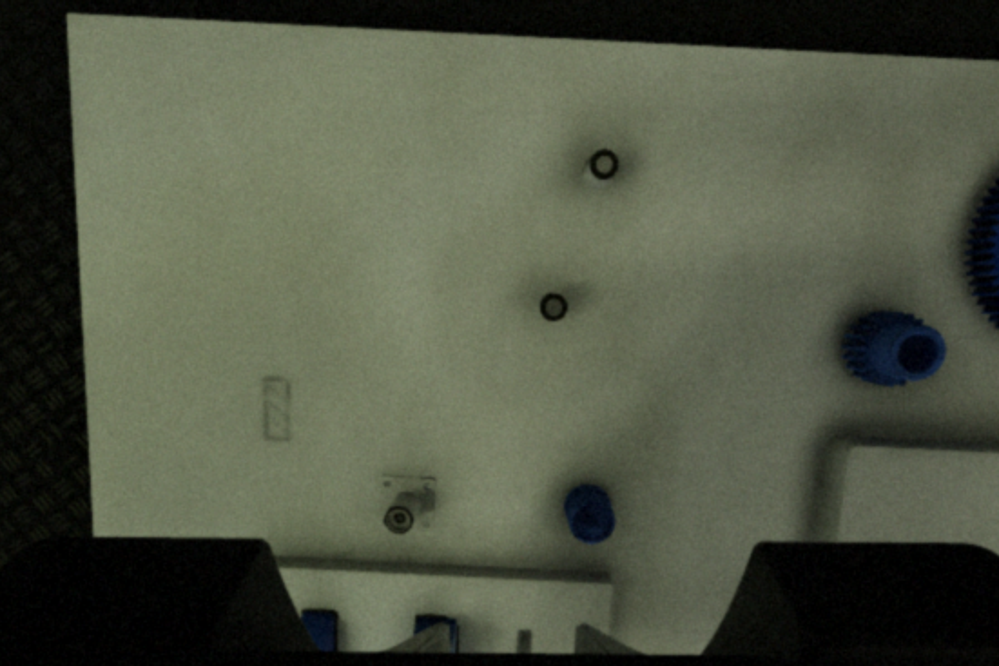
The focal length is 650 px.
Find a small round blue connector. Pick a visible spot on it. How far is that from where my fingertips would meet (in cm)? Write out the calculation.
Where the fingertips would meet: at (512, 638), depth ≈ 15.6 cm
Small round blue connector: at (591, 514), depth ≈ 19.3 cm
Forward = object depth − fingertip depth = 19.3 − 15.6 = 3.7 cm
Right of the fingertips ≈ 2.4 cm
Down from the fingertips ≈ -2.3 cm
Total distance = √(forward² + right² + down²) = √(3.7² + 2.4² + (-2.3)²) = 5.0 cm
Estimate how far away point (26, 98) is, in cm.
19.7
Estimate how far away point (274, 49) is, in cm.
18.7
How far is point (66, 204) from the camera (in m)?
0.201
